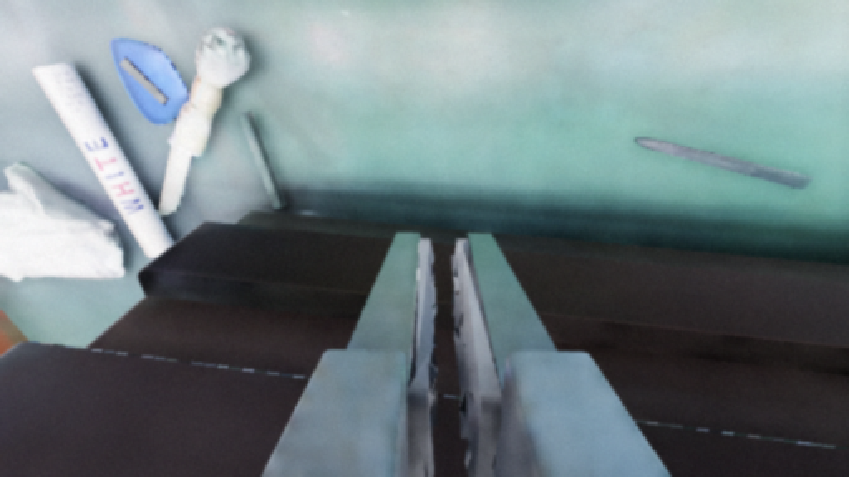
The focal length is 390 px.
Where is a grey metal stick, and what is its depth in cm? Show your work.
Position in the image: (674, 149)
Edges: (636, 142), (810, 183)
Apparent span = sqrt((810 - 636)^2 + (183 - 142)^2) = 179 px
Actual span ≈ 8.0 cm
Distance from the camera = focal length * actual span / apparent span = 390 * 8.0 / 179 = 17.4 cm
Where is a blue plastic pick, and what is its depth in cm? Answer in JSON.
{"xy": [163, 72], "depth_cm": 18.8}
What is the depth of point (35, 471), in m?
0.078
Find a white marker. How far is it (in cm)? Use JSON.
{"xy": [78, 115], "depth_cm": 19.1}
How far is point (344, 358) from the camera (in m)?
0.033
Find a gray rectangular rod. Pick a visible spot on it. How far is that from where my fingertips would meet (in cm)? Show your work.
Where the fingertips would meet: at (443, 273), depth ≈ 7.4 cm
Gray rectangular rod: at (276, 197), depth ≈ 21.1 cm
Ahead = object depth - fingertip depth = 21.1 - 7.4 = 13.7 cm
Right of the fingertips ≈ -8.5 cm
Down from the fingertips ≈ -2.9 cm
Distance = sqrt(ahead^2 + right^2 + down^2) = sqrt(13.7^2 + (-8.5)^2 + (-2.9)^2) = 16.4 cm
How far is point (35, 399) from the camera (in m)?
0.092
